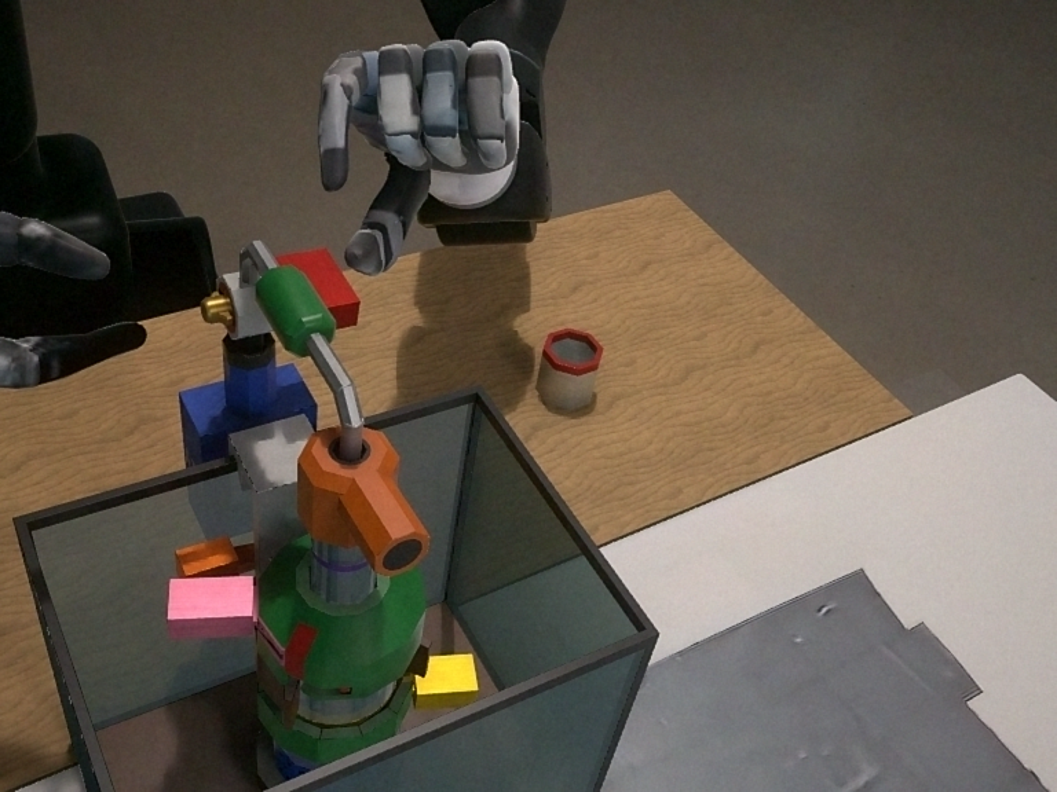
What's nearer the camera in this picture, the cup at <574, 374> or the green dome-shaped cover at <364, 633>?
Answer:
The green dome-shaped cover is closest.
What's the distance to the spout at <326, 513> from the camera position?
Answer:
378 mm from the camera.
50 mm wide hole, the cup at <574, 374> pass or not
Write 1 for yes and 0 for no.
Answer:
1
